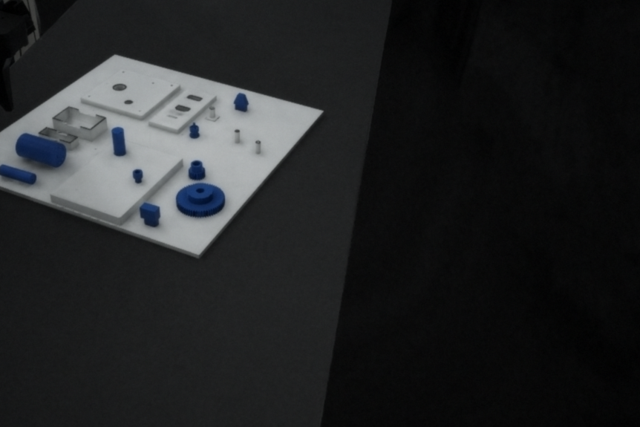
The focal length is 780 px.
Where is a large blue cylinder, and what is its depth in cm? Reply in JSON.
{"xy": [29, 144], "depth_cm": 104.7}
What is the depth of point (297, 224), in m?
0.999
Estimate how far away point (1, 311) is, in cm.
85.2
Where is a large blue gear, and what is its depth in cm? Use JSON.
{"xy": [202, 206], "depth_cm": 99.3}
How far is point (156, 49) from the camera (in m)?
1.364
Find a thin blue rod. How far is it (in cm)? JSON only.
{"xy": [5, 169], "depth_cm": 102.6}
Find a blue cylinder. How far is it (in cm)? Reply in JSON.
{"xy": [118, 147], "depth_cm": 105.6}
